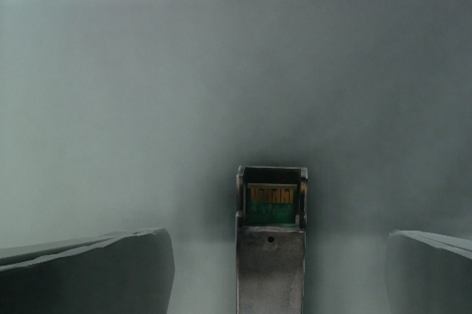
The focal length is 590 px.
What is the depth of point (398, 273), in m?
0.098
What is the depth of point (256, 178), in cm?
11.5
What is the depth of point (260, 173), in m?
0.114
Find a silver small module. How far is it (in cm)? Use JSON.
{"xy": [273, 215], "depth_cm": 11.3}
